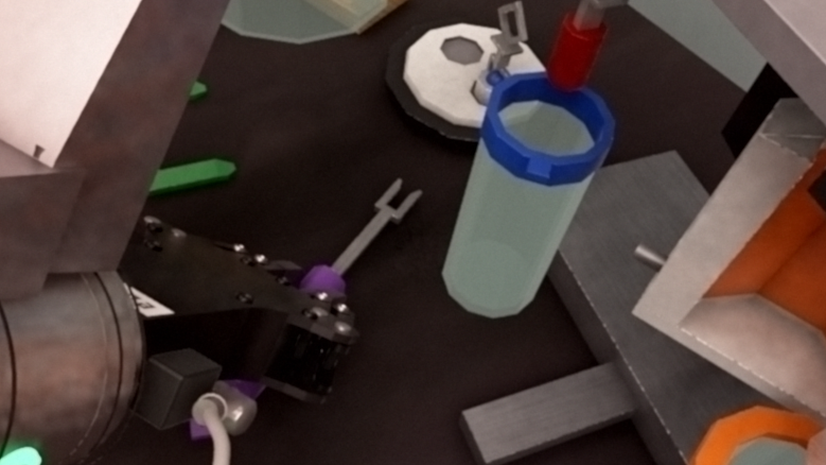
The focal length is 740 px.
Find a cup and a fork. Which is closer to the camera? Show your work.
Cup: at (511, 170), depth ≈ 27.4 cm
Fork: at (321, 280), depth ≈ 31.8 cm
Compare the depths: 27.4 < 31.8
Answer: cup
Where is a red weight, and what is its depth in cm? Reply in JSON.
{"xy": [586, 26], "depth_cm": 23.9}
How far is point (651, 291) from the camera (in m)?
0.24
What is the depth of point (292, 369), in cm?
24.6
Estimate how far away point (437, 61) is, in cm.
42.9
